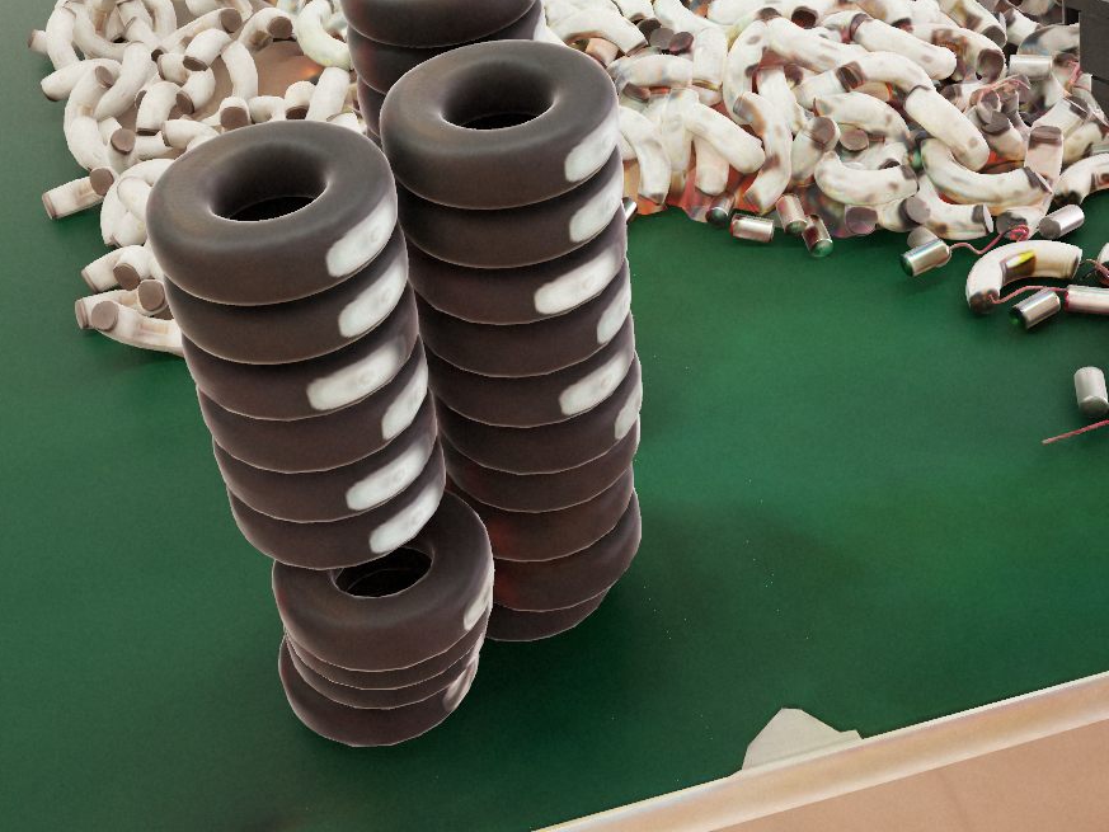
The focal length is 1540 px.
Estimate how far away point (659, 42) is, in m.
0.77
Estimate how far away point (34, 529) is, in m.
0.62
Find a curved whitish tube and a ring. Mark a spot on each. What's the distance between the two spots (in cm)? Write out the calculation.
Curved whitish tube: pixel (1070, 189), depth ≈ 69.3 cm
Ring: pixel (468, 92), depth ≈ 45.8 cm
Offset in the image plane ≈ 27.3 cm
Depth offset = 69.3 − 45.8 = 23.5 cm
Straight-line distance = √(offset in the image plane² + depth offset²) = √(27.3² + 23.5²) = 36.0 cm
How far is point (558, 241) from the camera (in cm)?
43.6
